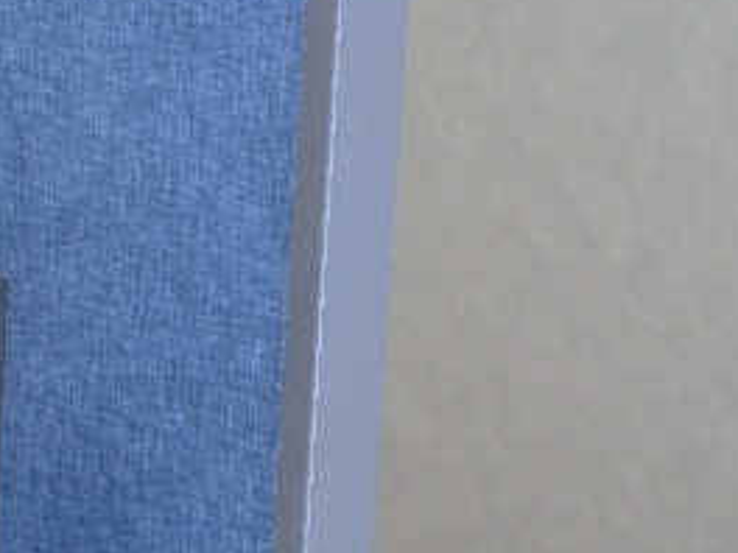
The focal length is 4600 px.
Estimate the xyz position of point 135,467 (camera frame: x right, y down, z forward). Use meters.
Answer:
(-0.115, 0.094, 2.265)

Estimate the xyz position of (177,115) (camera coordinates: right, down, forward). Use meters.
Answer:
(-0.093, -0.078, 2.225)

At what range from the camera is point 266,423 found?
86.09 inches

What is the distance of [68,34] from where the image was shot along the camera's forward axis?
2286 mm

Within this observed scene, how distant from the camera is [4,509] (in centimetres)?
234.9

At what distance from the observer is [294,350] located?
216.0 cm

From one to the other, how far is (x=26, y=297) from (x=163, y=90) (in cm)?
15.5

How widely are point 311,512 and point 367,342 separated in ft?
0.277

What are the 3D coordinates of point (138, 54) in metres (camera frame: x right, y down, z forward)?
(-0.112, -0.108, 2.245)

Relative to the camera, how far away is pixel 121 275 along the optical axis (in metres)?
2.265

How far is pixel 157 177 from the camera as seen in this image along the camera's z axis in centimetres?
223.9

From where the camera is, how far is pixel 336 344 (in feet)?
7.075

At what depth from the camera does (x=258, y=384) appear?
2190mm

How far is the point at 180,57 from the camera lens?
222.1cm
